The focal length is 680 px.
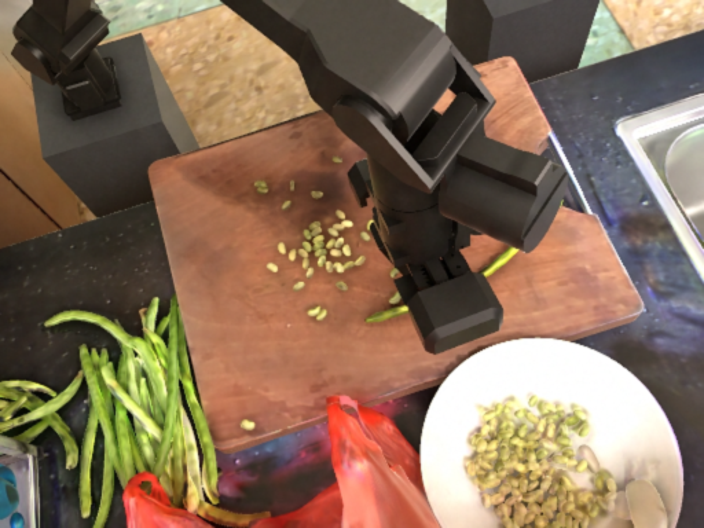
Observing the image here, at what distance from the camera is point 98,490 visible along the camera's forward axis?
60.4cm

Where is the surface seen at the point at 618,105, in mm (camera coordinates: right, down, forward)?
(284, -170, 723)

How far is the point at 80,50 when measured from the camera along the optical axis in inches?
25.68

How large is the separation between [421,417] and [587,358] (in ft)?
0.502

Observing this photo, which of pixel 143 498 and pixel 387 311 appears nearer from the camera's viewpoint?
pixel 143 498

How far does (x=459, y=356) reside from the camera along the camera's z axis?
0.602m

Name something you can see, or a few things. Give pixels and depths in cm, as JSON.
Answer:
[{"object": "shelled beans", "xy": [568, 505], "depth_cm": 55.1}, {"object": "white dish", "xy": [652, 444], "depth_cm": 55.6}, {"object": "long yellow-green pod", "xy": [502, 261], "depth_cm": 62.0}, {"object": "bean pod", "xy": [197, 413], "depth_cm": 59.9}]

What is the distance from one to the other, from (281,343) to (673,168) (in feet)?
1.639

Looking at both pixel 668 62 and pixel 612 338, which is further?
pixel 668 62

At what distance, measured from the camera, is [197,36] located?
180.5cm

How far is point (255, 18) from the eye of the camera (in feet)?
1.302

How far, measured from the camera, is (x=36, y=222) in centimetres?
121.1

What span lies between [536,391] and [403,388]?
0.118 m

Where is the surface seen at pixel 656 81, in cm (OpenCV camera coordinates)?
(32.9, -19.7, 73.1)

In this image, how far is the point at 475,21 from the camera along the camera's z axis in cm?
85.2

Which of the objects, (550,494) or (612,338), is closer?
(550,494)

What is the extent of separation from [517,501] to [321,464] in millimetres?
170

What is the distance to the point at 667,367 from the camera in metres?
0.605
